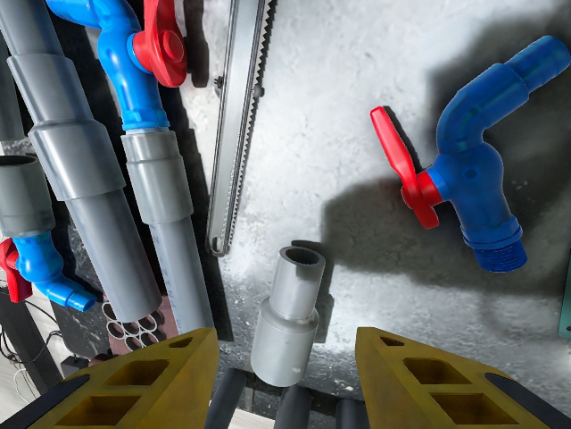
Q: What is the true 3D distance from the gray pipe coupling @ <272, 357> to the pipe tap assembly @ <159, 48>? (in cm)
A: 18.4 centimetres
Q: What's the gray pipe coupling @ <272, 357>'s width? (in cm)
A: 4.0 centimetres
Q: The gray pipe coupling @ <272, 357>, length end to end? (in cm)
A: 9.1 centimetres
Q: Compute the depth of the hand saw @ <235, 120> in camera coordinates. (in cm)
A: 15.4 centimetres
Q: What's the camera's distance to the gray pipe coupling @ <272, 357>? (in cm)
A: 16.2 centimetres
